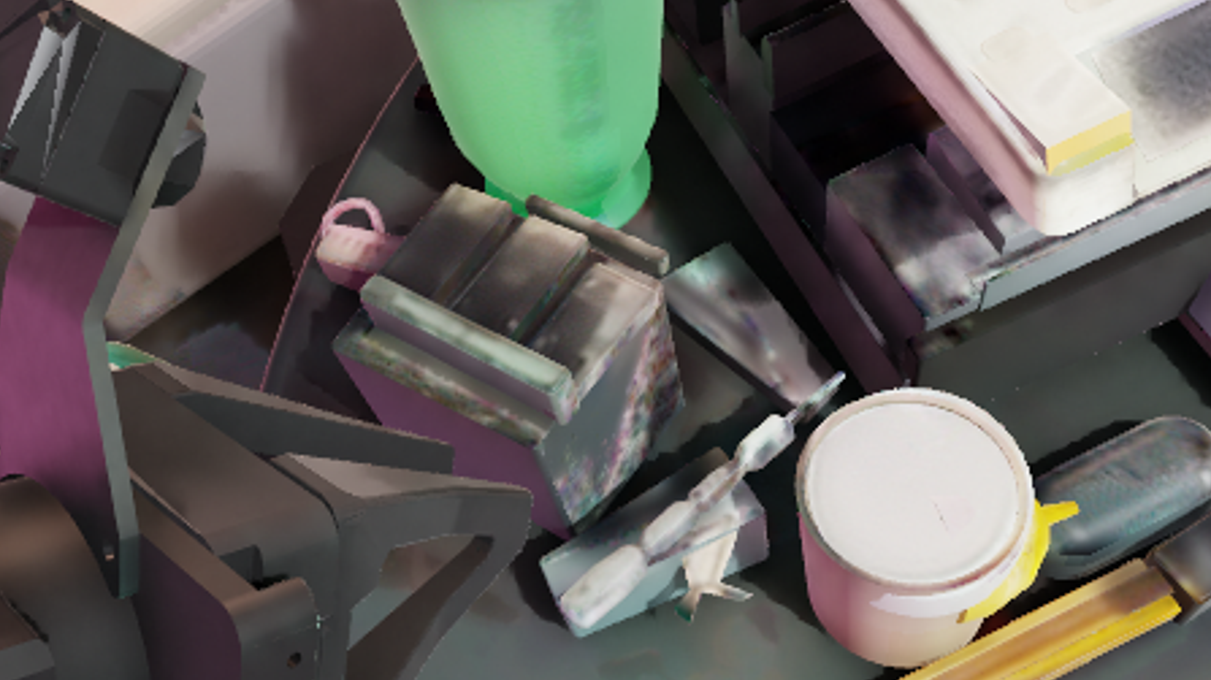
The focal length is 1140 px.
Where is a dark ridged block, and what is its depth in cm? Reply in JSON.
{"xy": [483, 321], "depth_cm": 31.1}
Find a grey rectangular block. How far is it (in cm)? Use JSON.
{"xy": [743, 532], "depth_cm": 31.4}
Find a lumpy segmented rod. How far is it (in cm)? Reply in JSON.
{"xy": [621, 575], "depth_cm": 30.7}
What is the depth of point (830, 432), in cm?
28.8
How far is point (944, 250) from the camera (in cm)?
30.1
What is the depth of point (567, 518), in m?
0.33
